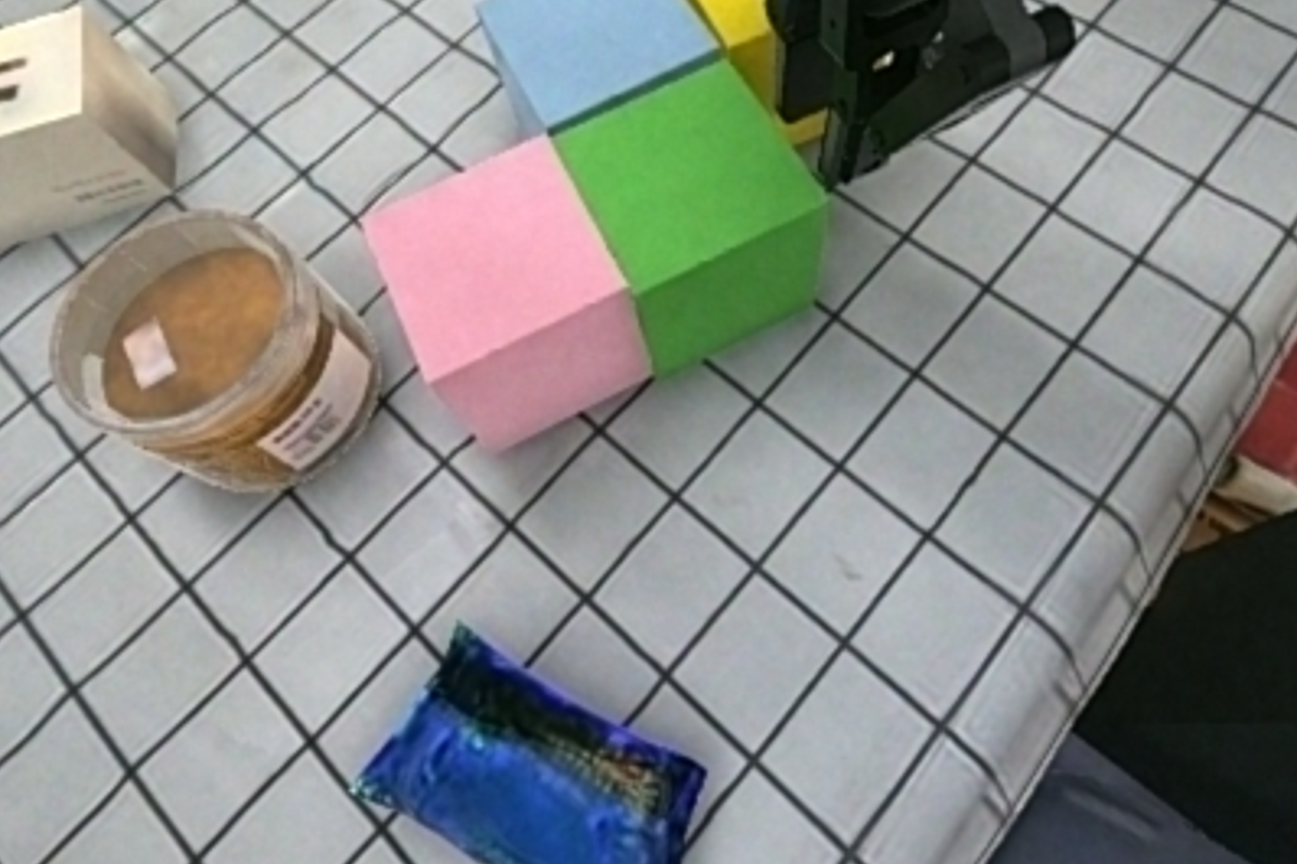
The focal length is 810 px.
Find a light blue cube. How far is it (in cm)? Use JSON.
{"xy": [630, 24], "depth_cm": 29.7}
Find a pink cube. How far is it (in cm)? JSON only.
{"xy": [513, 291], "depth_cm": 25.5}
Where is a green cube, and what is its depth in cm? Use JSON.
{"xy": [718, 282], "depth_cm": 26.8}
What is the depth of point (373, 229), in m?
0.269
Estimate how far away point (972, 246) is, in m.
0.326
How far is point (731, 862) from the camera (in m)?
0.249
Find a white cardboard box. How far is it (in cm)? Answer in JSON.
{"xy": [50, 109], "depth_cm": 32.0}
